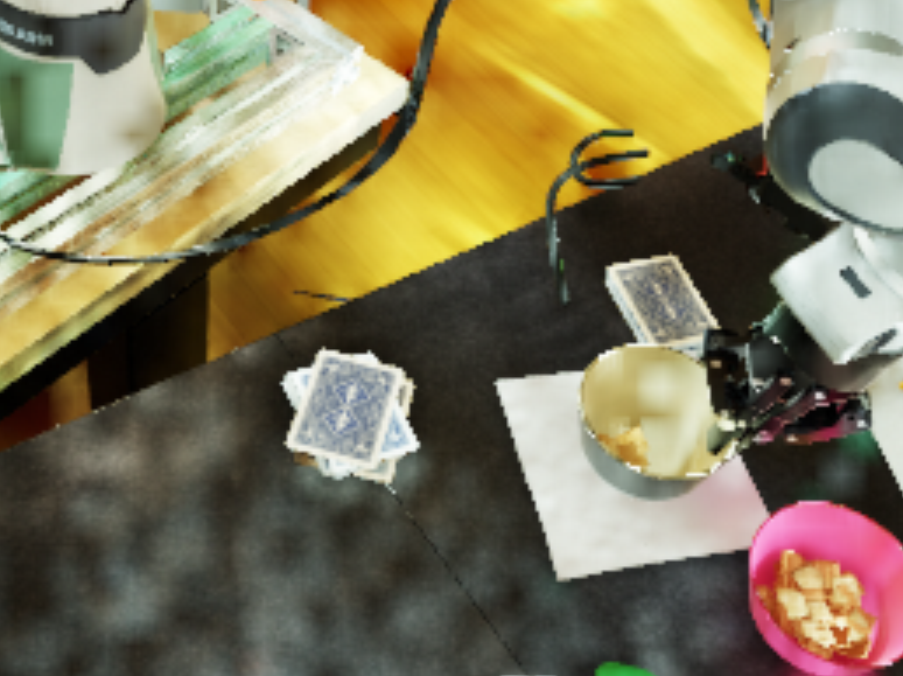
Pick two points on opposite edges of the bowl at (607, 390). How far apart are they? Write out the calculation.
Actual size ≈ 11.4 cm
Opposite edges: (613, 347), (682, 493)
Apparent size = √((682 - 613)² + (493 - 347)²) = 161 px
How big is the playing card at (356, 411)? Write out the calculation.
Actual size ≈ 6.2 cm
Opposite edges: (304, 395), (388, 421)
Apparent size = √((388 - 304)² + (421 - 395)²) = 88 px
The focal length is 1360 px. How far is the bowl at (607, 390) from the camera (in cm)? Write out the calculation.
Depth = focal length · actual size / apparent size = 1360 · 11.4 / 161 = 96.3 cm
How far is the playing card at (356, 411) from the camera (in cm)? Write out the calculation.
Depth = focal length · actual size / apparent size = 1360 · 6.2 / 88 = 95.8 cm
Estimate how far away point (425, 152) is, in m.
2.269
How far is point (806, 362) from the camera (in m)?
0.842
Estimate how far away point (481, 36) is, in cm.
251.7
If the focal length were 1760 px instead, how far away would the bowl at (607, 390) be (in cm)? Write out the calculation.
Depth = focal length · actual size / apparent size = 1760 · 11.4 / 161 = 124.6 cm
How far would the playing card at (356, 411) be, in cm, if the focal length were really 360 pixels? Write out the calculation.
Depth = focal length · actual size / apparent size = 360 · 6.2 / 88 = 25.4 cm
